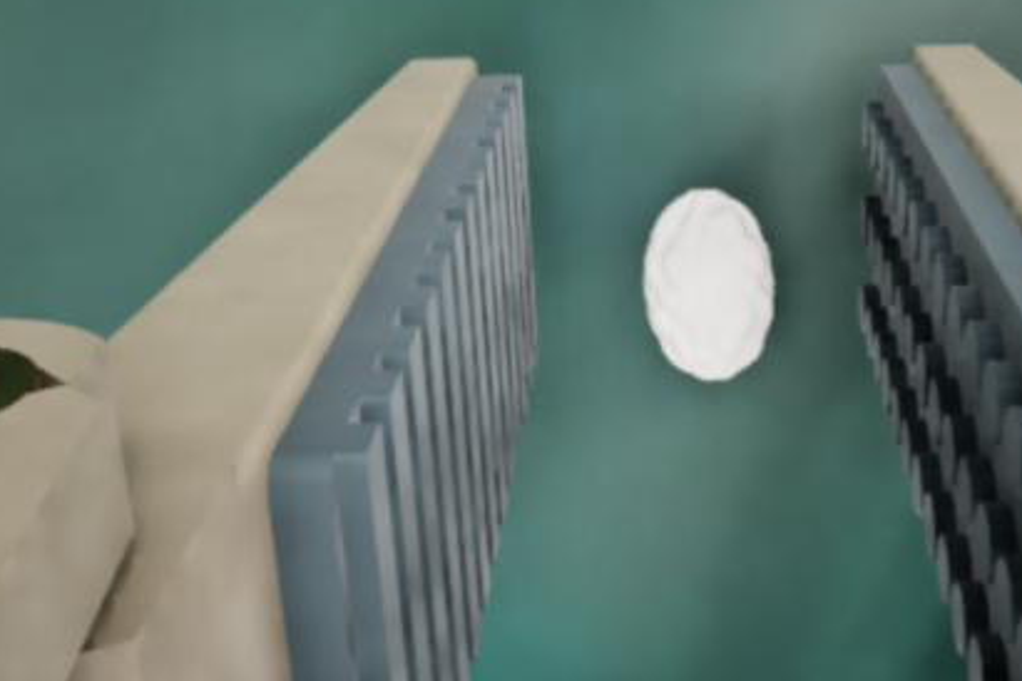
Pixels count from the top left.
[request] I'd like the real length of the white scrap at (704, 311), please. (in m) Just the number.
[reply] 0.014
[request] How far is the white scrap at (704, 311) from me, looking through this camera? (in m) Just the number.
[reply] 0.111
